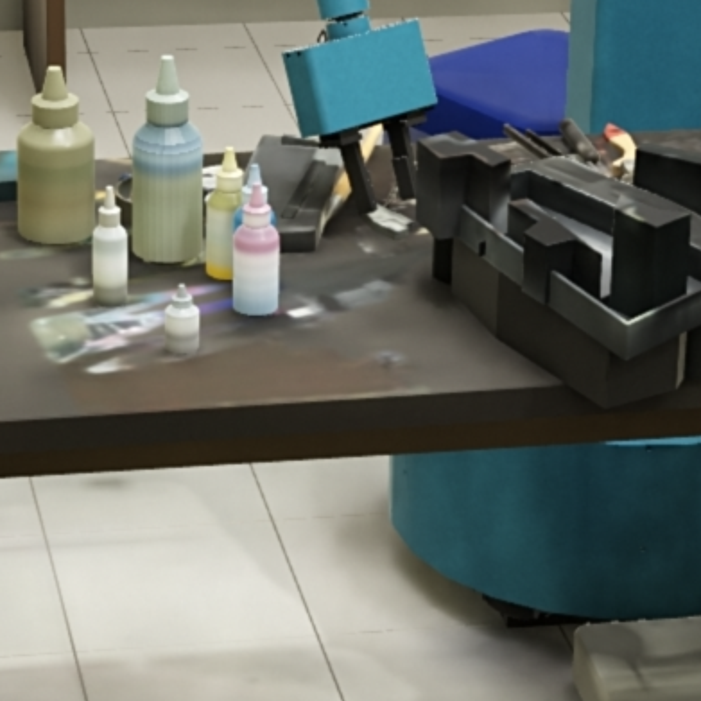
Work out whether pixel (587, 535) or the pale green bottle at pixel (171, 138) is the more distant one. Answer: Pixel (587, 535)
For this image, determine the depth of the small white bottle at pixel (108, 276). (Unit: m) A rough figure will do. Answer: 3.0 meters
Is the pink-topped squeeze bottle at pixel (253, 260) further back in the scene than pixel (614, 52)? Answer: No
